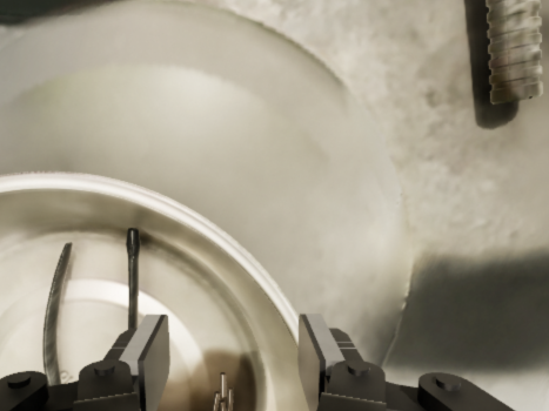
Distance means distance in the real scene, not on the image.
Let me check the distance from point column 167, row 106 to point column 242, row 101. Reply in plain English.
Answer: Around 3.7 cm.
For this image, determine the depth of point column 167, row 106. Reply in plain English.
Answer: I'd say 22.2 cm.
Depth estimate for point column 242, row 101, please. Reply in plain English.
Answer: It's 22.5 cm away.
camera to point column 471, row 40 distance pls
Reply in plain English.
Answer: Roughly 23.1 cm.
What depth does the camera see point column 544, row 216 at? Reply in plain English.
Answer: It's about 24.3 cm away.
between point column 500, row 377 and point column 124, row 371 which is further from camera
Reply in plain English.
Answer: Farther: point column 500, row 377
What's the 3D distance point column 471, row 40 to point column 544, row 216? Reply in plain English.
Answer: 9.3 cm or so.
